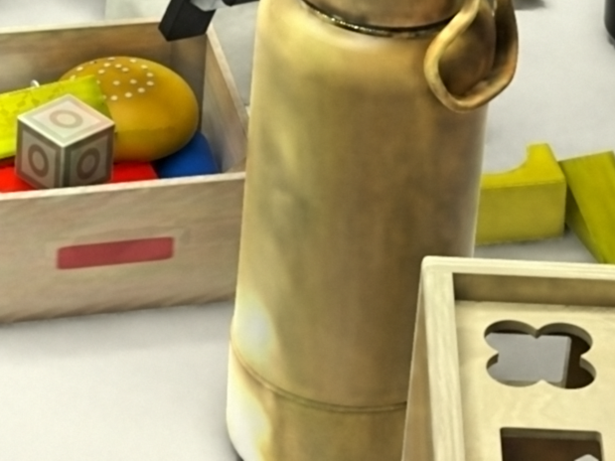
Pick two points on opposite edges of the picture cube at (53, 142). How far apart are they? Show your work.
True size ≈ 4.0 cm
Edges: (16, 141), (114, 144)
Size in the image = √((114 − 16)² + (144 − 141)²) = 98 px
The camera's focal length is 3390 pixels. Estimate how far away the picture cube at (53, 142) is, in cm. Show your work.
Distance from the camera = focal length × true size / size in the image = 3390 × 4.0 / 98 = 138.4 cm
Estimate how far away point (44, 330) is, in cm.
140.0
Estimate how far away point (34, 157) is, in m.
1.40
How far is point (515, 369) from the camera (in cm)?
140.4
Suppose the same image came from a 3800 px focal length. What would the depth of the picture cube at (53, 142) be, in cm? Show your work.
Distance from the camera = focal length × true size / size in the image = 3800 × 4.0 / 98 = 155.1 cm
